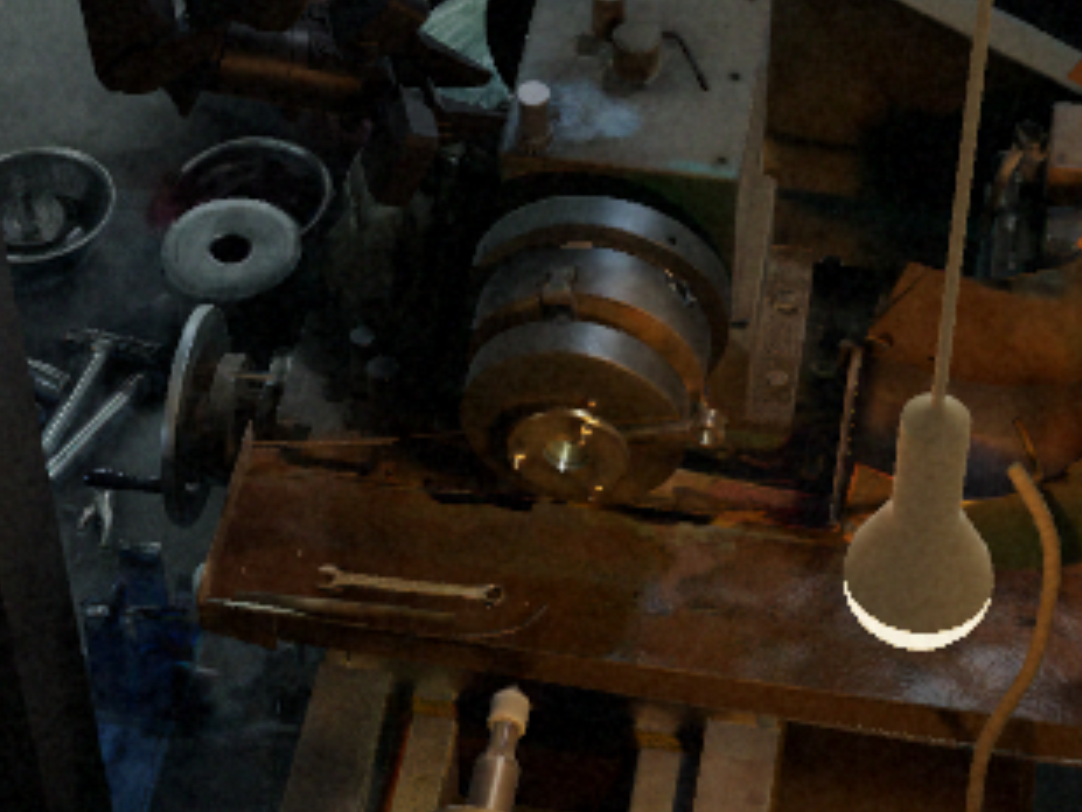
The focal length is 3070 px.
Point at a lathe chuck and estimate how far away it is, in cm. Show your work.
Pixel: (548, 348)
Edges: (590, 503), (601, 196)
Size in the image = sqrt((601 - 590)^2 + (503 - 196)^2) = 307 px
Actual size ≈ 20.2 cm
Depth = focal length * actual size / size in the image = 3070 * 20.2 / 307 = 202.0 cm
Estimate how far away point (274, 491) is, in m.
2.169
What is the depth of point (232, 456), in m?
2.306
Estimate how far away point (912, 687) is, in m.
2.018
